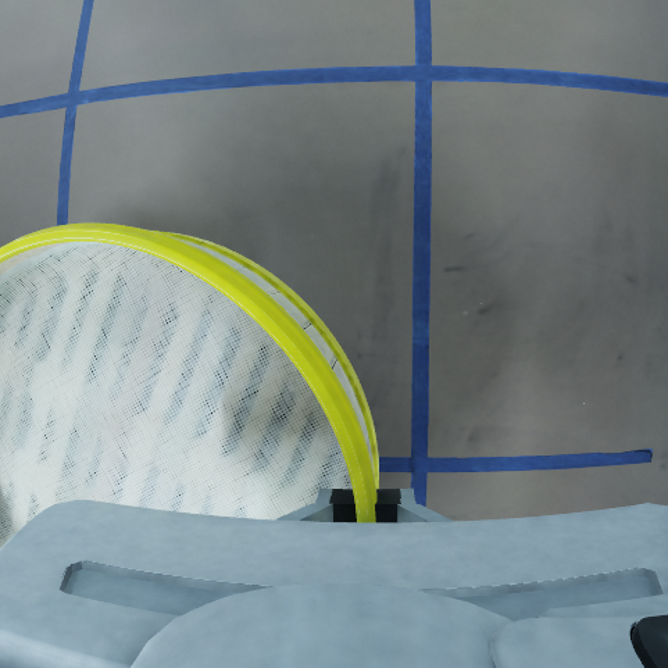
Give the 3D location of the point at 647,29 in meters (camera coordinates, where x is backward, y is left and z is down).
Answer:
(-0.270, -0.203, -0.196)

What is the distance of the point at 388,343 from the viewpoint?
1.047ft

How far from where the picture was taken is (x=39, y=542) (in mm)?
127

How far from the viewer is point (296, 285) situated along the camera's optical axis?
322mm

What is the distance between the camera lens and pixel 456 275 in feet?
1.013

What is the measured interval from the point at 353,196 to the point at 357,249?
0.031m

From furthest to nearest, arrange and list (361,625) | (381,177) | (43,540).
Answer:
1. (381,177)
2. (43,540)
3. (361,625)

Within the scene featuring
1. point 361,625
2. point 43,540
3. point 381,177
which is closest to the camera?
point 361,625

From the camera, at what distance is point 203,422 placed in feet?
0.727

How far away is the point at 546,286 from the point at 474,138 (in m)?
0.099

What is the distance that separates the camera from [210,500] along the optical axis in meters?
0.225

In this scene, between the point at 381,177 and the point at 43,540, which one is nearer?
the point at 43,540

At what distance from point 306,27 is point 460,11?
9.8 cm

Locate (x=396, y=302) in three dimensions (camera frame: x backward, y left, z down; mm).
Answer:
(-315, -37, -19)

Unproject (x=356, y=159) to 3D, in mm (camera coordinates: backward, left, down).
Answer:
(-308, -12, -103)

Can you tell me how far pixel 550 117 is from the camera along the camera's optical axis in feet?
0.946

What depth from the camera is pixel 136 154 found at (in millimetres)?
326

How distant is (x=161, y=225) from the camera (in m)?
0.329

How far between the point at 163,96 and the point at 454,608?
1.115 ft

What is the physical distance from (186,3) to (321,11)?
96 mm

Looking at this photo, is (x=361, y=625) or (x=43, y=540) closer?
(x=361, y=625)

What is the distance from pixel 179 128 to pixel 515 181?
0.213m

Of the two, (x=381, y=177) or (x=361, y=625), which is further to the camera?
(x=381, y=177)
